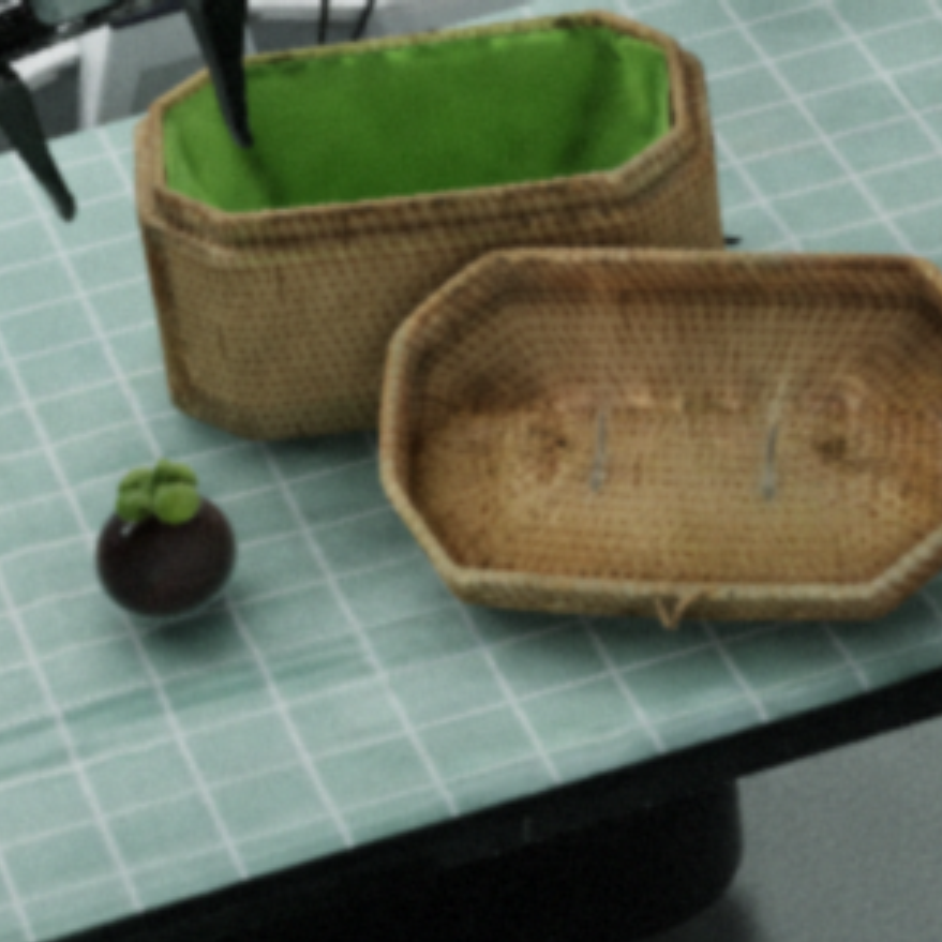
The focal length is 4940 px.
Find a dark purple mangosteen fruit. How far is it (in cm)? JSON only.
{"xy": [155, 564], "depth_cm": 219.0}
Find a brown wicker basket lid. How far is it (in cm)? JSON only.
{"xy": [840, 374], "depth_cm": 219.1}
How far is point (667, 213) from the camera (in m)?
2.249
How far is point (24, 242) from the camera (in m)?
2.488
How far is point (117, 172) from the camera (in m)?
2.526
